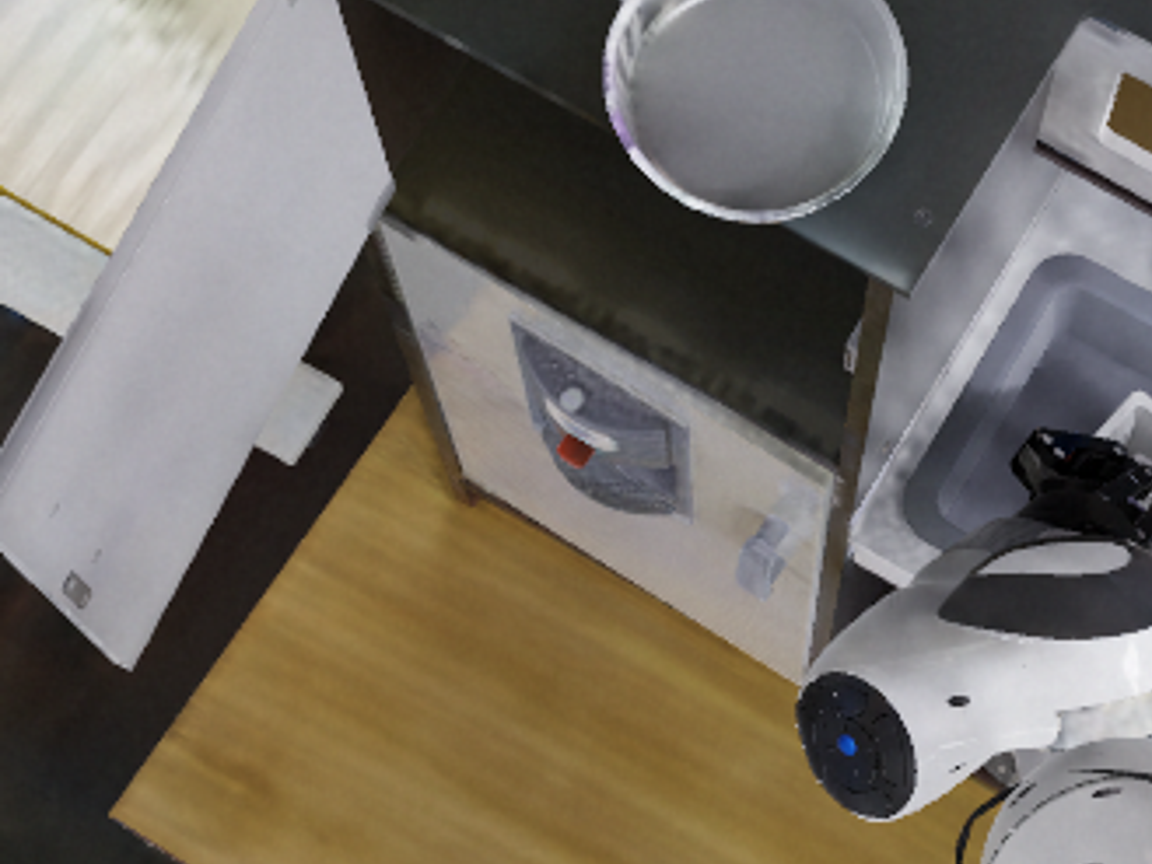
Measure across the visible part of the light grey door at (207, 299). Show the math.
True size ≈ 28.1 cm
Edges: (45, 596), (349, 41)
Size in the image = √((349 - 45)² + (596 - 41)²) = 633 px
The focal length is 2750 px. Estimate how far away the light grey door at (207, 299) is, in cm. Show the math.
Depth = focal length × true size / size in the image = 2750 × 28.1 / 633 = 122.1 cm
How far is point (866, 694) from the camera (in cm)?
117.3
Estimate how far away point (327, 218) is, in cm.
132.1
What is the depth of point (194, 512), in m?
1.317
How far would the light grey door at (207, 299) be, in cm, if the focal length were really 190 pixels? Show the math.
Depth = focal length × true size / size in the image = 190 × 28.1 / 633 = 8.4 cm
